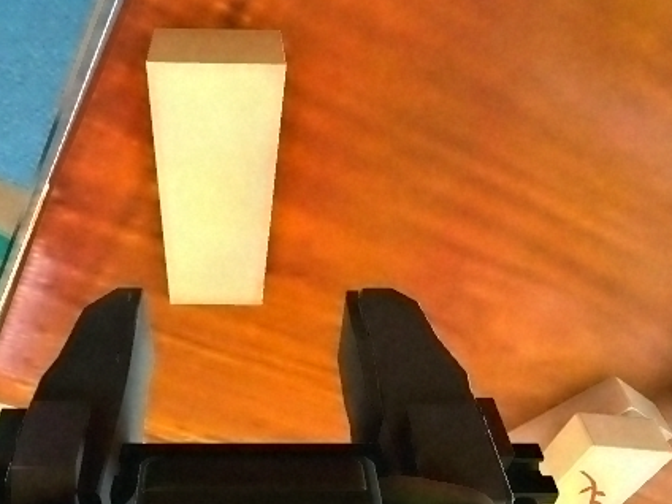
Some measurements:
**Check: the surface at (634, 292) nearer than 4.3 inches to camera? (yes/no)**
no

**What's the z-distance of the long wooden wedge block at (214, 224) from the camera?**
6.7 inches

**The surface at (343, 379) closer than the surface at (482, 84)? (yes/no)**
yes

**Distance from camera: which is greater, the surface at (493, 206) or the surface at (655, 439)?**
the surface at (655, 439)

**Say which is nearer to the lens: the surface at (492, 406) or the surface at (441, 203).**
the surface at (492, 406)

